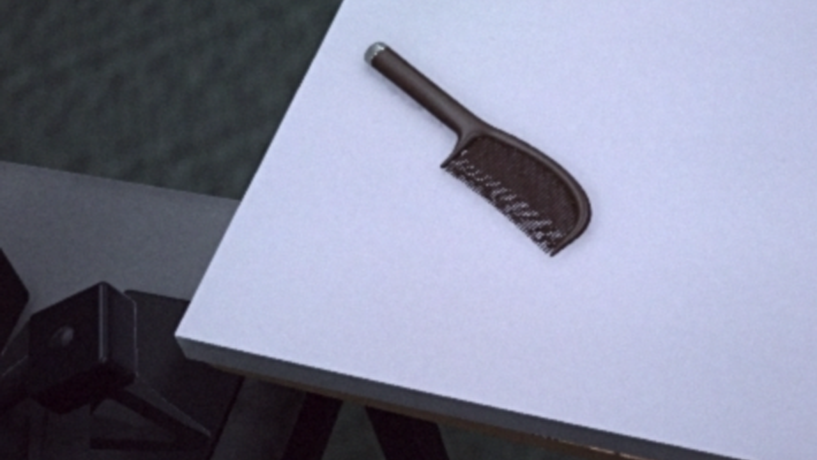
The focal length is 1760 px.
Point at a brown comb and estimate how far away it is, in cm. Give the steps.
Position in the image: (473, 144)
Edges: (448, 173), (489, 124)
Size in pixels = √((489 - 448)² + (173 - 124)²) = 64 px
Real size ≈ 4.3 cm
Distance = focal length · real size / size in pixels = 1760 · 4.3 / 64 = 118.2 cm
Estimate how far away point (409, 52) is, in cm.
121.8
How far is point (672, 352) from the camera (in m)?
1.04
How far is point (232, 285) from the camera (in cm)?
111.5
